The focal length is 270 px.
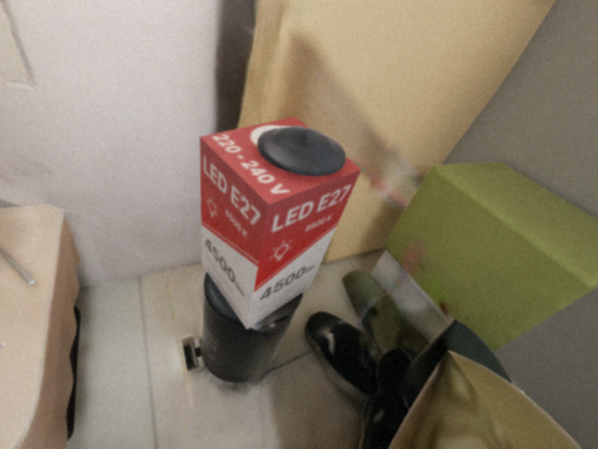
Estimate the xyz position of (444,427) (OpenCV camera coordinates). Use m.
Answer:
(0.070, 0.099, 0.128)

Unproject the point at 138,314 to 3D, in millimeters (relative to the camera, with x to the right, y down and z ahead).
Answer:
(-363, 206, 617)

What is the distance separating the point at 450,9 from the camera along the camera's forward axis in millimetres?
413

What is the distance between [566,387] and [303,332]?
625 mm

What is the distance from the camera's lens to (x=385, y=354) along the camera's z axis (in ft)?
1.80

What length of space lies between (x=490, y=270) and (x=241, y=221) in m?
0.43

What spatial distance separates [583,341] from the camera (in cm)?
56.9

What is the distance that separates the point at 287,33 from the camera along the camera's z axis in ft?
1.13

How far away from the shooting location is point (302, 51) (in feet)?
1.20

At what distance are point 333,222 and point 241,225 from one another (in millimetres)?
129

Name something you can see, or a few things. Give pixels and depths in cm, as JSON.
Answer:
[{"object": "green box", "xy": [526, 270], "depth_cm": 41.1}, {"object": "round black lid", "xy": [308, 151], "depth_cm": 29.0}, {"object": "black pedal bin", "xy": [253, 354], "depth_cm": 47.7}]

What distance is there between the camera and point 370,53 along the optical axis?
40.5cm

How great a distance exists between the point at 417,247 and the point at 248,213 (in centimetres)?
43.9

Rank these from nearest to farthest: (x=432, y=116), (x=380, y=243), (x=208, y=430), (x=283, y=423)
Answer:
(x=208, y=430), (x=283, y=423), (x=432, y=116), (x=380, y=243)

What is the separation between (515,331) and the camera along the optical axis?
1.433 feet

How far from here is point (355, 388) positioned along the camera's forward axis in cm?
60.2

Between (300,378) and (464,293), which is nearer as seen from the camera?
(464,293)

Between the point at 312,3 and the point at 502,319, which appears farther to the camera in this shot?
the point at 502,319
